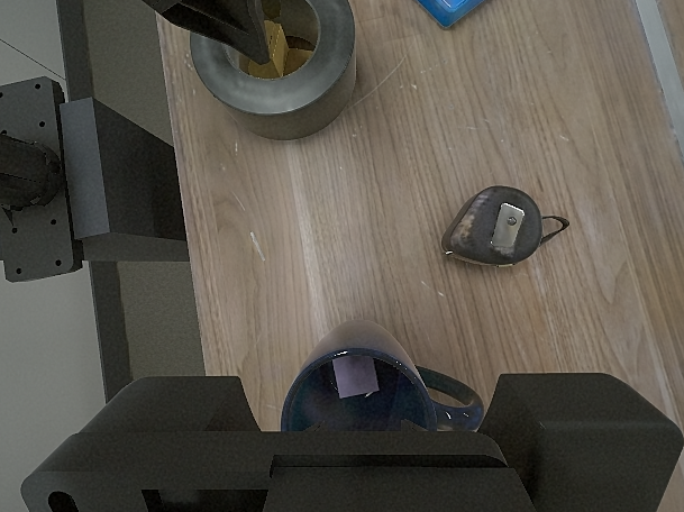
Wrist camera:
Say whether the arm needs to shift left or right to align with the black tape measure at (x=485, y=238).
right
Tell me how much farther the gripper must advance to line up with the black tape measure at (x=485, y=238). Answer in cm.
10.4
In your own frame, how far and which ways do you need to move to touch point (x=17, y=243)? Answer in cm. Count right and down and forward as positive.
-33.1, -5.0, 14.5
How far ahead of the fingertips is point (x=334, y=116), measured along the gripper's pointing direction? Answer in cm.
17.4
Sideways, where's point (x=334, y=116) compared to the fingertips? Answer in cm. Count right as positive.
-2.5
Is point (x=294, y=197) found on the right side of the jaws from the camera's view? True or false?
false
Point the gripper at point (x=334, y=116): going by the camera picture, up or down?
up
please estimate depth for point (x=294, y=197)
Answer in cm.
26.5
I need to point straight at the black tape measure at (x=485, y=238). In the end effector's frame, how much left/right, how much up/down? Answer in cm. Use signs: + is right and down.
9.6, -6.9
